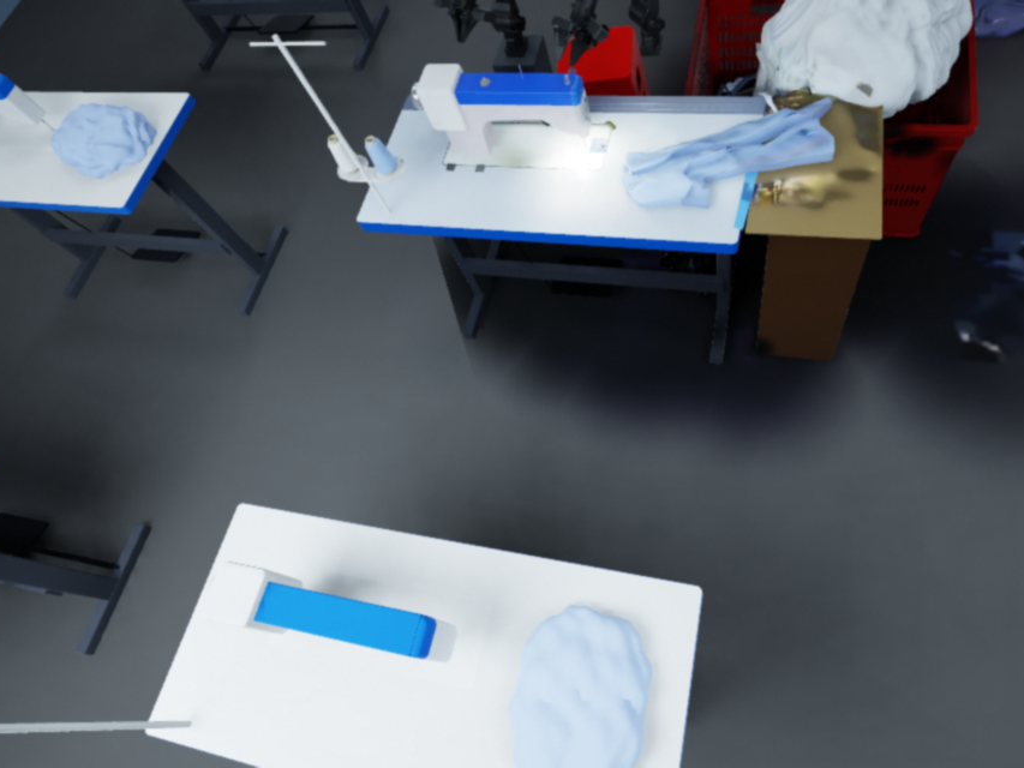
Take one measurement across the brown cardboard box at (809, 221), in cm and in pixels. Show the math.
True size ≈ 83.6 cm
Edges: (783, 356), (834, 96)
Size in the image = √((834 - 783)² + (356 - 96)²) = 265 px
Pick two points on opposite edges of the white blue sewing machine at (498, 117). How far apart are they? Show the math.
True size ≈ 45.8 cm
Edges: (428, 117), (590, 117)
Size in the image = 590 - 428 = 162 px
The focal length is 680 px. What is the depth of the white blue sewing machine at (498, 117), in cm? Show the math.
Distance = focal length × true size / size in the image = 680 × 45.8 / 162 = 192.2 cm
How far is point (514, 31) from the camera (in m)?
2.12
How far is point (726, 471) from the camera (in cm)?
225.0
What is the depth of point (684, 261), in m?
2.38
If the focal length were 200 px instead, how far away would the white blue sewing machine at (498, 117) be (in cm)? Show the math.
Distance = focal length × true size / size in the image = 200 × 45.8 / 162 = 56.5 cm
